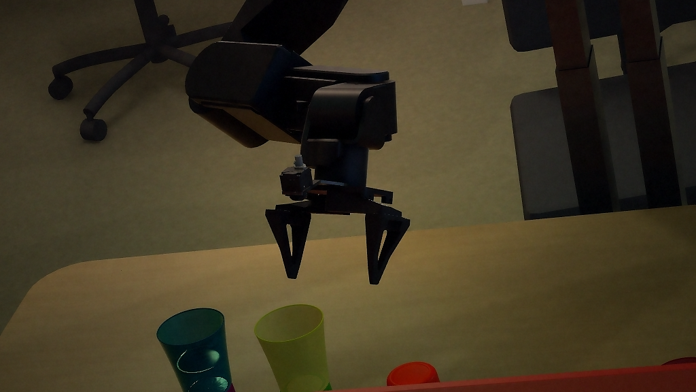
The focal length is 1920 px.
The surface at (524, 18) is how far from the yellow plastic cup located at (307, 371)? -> about 1.51 m
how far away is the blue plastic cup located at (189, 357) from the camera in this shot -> about 2.09 m
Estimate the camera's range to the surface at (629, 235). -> about 2.43 m
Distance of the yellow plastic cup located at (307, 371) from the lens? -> about 2.07 m
